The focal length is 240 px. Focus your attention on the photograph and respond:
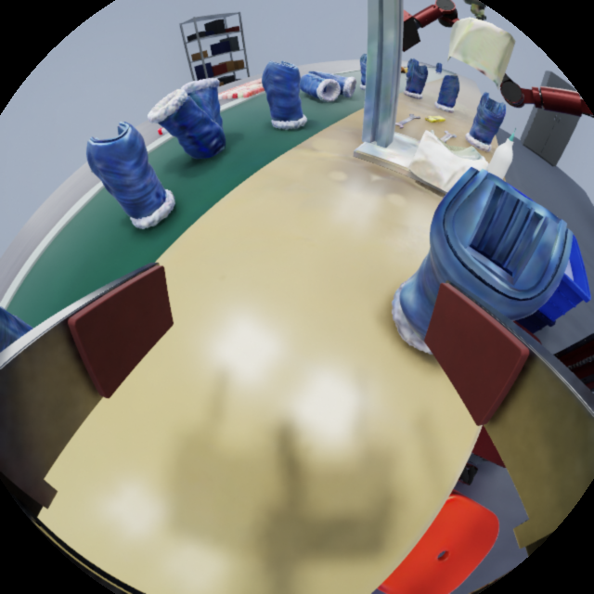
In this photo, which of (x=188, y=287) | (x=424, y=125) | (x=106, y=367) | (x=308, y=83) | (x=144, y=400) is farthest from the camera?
(x=308, y=83)

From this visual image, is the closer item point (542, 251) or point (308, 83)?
point (542, 251)

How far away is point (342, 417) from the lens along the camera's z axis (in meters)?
0.161

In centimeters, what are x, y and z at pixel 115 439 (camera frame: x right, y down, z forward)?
(-16.8, 13.2, 14.9)

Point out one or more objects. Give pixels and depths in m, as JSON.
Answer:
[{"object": "blue trouser legs", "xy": [202, 130], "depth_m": 0.307}]

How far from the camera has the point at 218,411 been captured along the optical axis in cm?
16.7

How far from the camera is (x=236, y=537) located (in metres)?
0.113

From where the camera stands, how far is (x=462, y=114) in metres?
0.544

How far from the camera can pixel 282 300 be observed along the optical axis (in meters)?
0.212

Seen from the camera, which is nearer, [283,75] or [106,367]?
[106,367]

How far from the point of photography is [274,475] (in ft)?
0.465

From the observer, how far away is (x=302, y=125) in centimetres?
40.5

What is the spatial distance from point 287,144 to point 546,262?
0.421 metres

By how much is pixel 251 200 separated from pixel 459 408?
0.319 meters

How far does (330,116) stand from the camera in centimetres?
44.6

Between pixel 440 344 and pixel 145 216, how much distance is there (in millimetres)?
344

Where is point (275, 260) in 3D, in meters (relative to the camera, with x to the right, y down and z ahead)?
(-0.021, -0.036, 0.234)

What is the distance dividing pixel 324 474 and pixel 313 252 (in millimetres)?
198
